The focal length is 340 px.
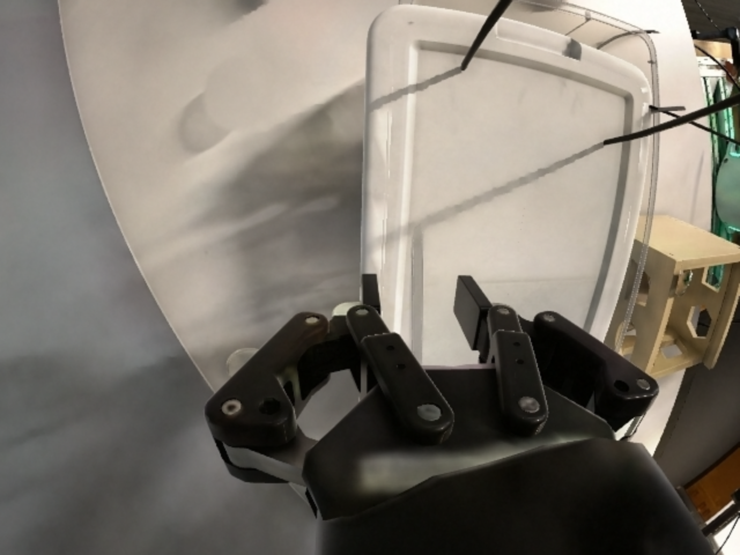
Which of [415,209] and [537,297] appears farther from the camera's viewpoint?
[537,297]

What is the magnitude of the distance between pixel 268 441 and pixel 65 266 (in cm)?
30.1

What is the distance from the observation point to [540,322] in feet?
0.388

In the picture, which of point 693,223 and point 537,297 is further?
point 693,223

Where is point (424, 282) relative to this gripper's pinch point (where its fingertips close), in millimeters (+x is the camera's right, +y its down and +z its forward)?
(13, -4, 48)

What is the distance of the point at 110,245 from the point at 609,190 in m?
0.461

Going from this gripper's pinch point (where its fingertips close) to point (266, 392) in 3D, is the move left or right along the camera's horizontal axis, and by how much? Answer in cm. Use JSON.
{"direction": "left", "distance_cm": 5.0}

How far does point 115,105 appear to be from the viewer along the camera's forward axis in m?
0.256

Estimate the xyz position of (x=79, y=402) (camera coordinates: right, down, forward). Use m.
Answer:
(-0.248, 0.107, 0.198)

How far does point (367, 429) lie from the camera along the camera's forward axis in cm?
7.5

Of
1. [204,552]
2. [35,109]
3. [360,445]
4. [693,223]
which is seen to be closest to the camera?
[360,445]

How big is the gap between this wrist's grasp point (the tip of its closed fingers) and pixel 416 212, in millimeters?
53

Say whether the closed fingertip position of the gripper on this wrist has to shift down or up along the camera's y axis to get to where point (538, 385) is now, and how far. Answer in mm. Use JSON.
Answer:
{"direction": "down", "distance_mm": 21}

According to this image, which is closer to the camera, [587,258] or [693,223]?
[587,258]

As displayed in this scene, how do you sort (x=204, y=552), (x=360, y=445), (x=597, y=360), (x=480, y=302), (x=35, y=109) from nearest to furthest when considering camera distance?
(x=360, y=445), (x=597, y=360), (x=480, y=302), (x=35, y=109), (x=204, y=552)

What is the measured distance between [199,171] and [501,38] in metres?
0.284

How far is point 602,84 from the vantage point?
15.7 centimetres

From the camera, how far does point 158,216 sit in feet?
1.010

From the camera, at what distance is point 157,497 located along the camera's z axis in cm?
23.6

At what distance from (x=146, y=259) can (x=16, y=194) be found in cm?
17.2

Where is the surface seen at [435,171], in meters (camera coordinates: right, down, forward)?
(0.038, -0.061, 0.187)

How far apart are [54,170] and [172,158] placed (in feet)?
0.435

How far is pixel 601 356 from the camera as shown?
3.70 inches

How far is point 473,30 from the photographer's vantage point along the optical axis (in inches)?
5.71

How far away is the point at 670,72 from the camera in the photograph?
23.8cm

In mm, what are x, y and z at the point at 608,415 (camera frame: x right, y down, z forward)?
(73, 42, 79)

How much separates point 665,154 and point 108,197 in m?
0.662
